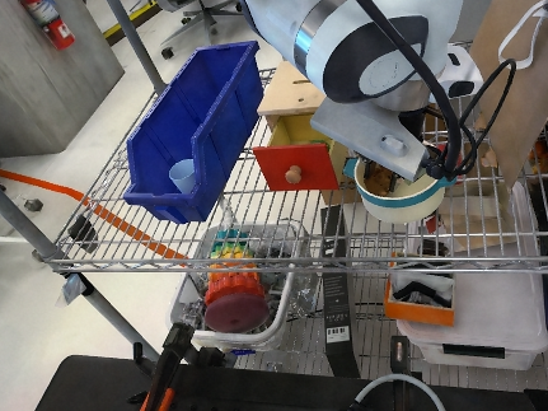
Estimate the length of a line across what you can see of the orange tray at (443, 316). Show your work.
Actual size ≈ 15.2 cm
Opposite edges: (385, 297), (454, 300)
Size in the image = √((454 − 385)² + (300 − 297)²) = 69 px
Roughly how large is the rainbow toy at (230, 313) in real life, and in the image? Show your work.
Actual size ≈ 15.0 cm
Opposite edges: (205, 313), (269, 313)
Size in the image = 269 − 205 = 64 px
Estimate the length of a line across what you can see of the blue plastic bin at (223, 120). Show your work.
Actual size ≈ 17.8 cm
Opposite edges: (153, 103), (244, 148)
Size in the image = √((244 − 153)² + (148 − 103)²) = 102 px
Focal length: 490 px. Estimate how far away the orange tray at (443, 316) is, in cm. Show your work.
Distance = focal length × actual size ÷ size in the image = 490 × 15.2 ÷ 69 = 107.9 cm
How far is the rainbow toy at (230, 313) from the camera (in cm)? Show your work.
Distance = focal length × actual size ÷ size in the image = 490 × 15.0 ÷ 64 = 114.8 cm
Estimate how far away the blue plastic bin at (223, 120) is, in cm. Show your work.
Distance = focal length × actual size ÷ size in the image = 490 × 17.8 ÷ 102 = 85.5 cm
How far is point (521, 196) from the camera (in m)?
1.18
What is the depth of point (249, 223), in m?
1.42
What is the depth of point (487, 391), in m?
0.47
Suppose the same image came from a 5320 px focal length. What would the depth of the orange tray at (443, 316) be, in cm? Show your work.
Distance = focal length × actual size ÷ size in the image = 5320 × 15.2 ÷ 69 = 1171.9 cm
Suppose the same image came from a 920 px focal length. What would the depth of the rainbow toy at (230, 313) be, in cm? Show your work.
Distance = focal length × actual size ÷ size in the image = 920 × 15.0 ÷ 64 = 215.6 cm
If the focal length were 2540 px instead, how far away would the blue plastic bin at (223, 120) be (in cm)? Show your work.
Distance = focal length × actual size ÷ size in the image = 2540 × 17.8 ÷ 102 = 443.3 cm
